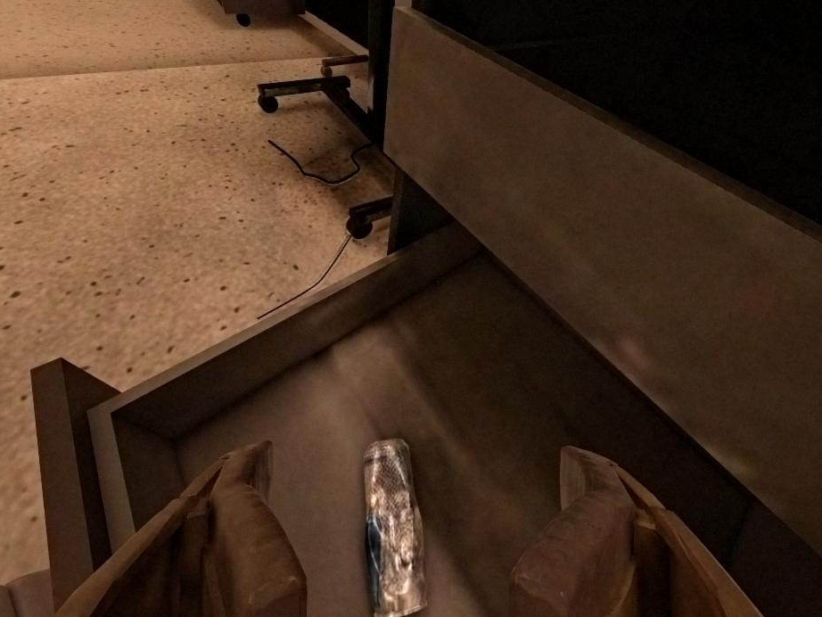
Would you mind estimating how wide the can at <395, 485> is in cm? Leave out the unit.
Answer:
5.6
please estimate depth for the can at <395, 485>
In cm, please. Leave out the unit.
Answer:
32.4
